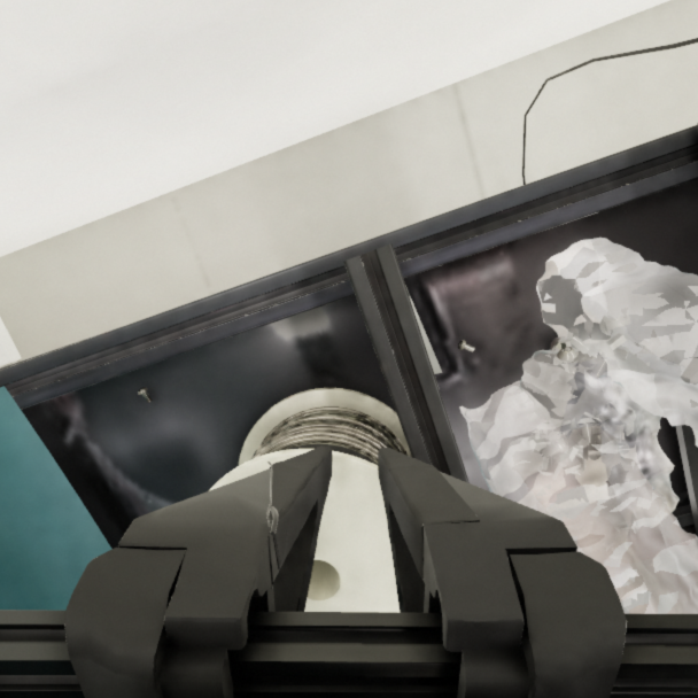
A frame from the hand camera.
[request] Is point (x=279, y=420) leftward or rightward of the gripper?
[reply] left
[request] What forward advance puts the fingertips level with point (x=279, y=420)? A rough figure will do.
[reply] 10 centimeters
